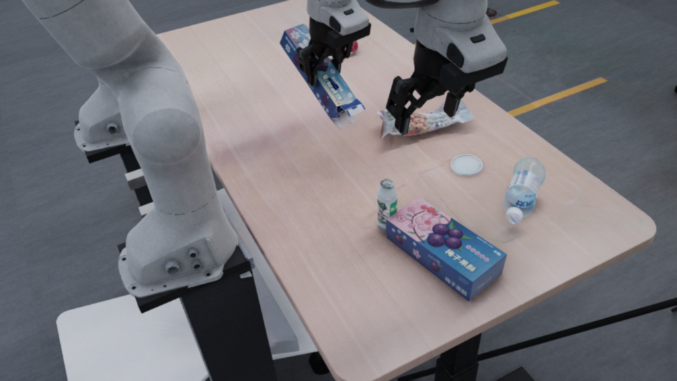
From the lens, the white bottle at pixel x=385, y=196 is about 1.06 metres away.
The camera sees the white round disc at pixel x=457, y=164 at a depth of 1.27 metres.
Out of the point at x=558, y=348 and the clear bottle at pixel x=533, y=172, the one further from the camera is the point at x=558, y=348.
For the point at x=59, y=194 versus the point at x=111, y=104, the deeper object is the point at x=59, y=194.
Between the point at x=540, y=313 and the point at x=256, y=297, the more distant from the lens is the point at x=540, y=313.
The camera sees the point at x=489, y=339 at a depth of 1.74 metres.
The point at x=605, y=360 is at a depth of 1.67 metres.
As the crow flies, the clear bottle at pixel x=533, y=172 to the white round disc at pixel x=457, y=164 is 0.18 metres.
